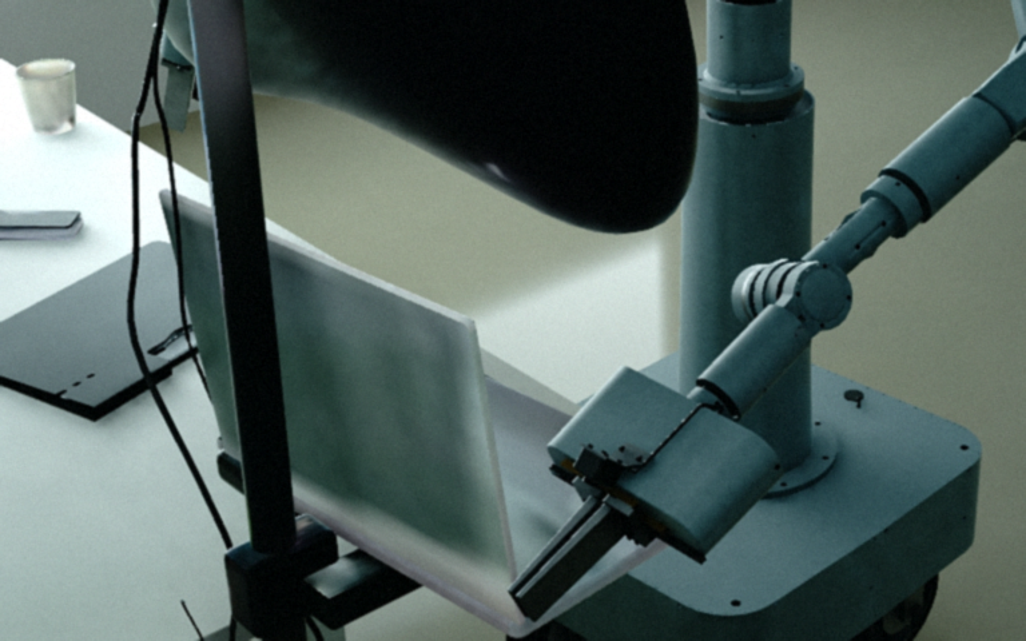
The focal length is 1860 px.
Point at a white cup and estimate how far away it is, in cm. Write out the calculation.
Position in the image: (44, 110)
Edge pixels: (22, 98), (76, 95)
Apparent span = √((76 - 22)² + (98 - 95)²) = 54 px
True span ≈ 7.1 cm
Distance from the camera = focal length × true span / apparent span = 1860 × 7.1 / 54 = 244.6 cm
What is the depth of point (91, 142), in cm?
252.6
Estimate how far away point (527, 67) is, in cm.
114.5
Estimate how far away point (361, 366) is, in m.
1.31
